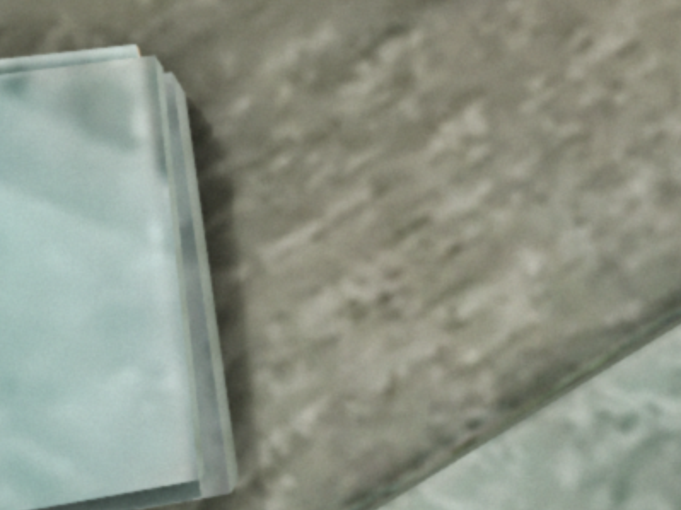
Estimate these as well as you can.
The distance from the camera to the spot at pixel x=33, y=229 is 0.123 m.
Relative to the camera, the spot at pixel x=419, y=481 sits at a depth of 0.140 m.
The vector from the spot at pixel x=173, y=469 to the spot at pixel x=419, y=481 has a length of 0.042 m.
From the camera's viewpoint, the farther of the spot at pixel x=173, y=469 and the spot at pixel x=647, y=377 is the spot at pixel x=647, y=377.
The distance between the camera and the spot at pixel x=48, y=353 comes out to 0.122 m.
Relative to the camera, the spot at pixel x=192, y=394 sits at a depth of 0.124 m.
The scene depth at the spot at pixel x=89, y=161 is 0.124 m.
